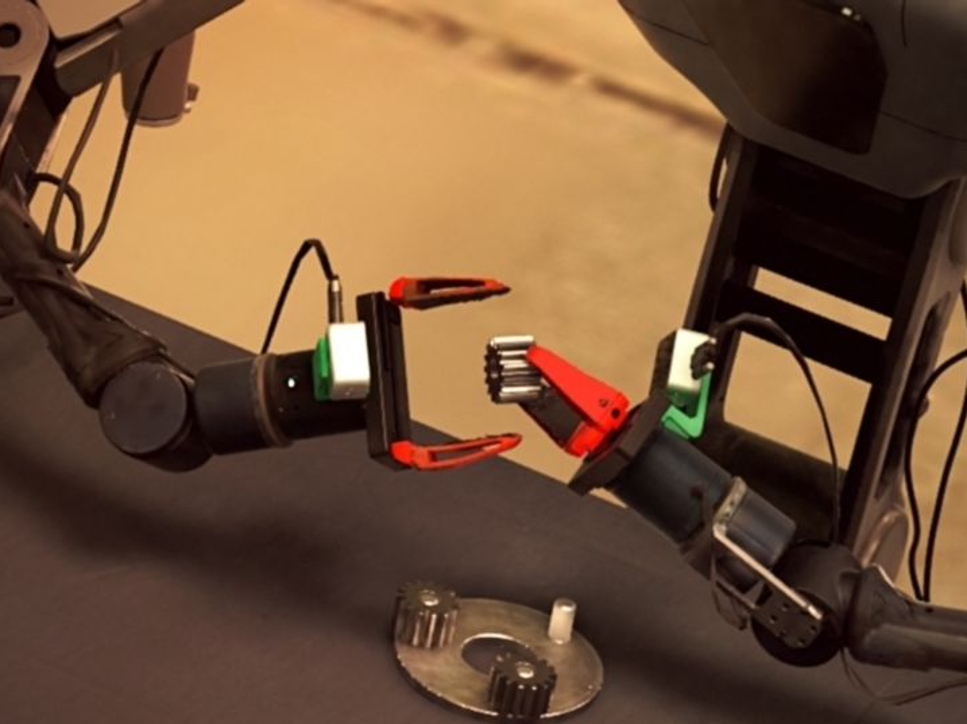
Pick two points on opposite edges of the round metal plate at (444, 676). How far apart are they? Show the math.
True span ≈ 13.9 cm
Edges: (395, 662), (601, 662)
Span in pixels = 601 - 395 = 206 px
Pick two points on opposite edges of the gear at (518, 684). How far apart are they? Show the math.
True span ≈ 4.2 cm
Edges: (489, 679), (553, 692)
Span in pixels = sqrt((553 - 489)^2 + (692 - 679)^2) = 65 px
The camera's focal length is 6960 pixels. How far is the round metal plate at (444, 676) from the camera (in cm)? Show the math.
Distance from the camera = focal length * true span / span in pixels = 6960 * 13.9 / 206 = 469.6 cm
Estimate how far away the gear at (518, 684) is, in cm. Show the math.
Distance from the camera = focal length * true span / span in pixels = 6960 * 4.2 / 65 = 449.7 cm
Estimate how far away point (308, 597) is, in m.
4.551
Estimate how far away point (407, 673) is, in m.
4.481
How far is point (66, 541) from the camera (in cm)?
455.7
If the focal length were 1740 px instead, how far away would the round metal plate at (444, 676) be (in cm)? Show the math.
Distance from the camera = focal length * true span / span in pixels = 1740 * 13.9 / 206 = 117.4 cm
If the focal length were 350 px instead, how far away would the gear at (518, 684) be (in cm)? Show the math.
Distance from the camera = focal length * true span / span in pixels = 350 * 4.2 / 65 = 22.6 cm
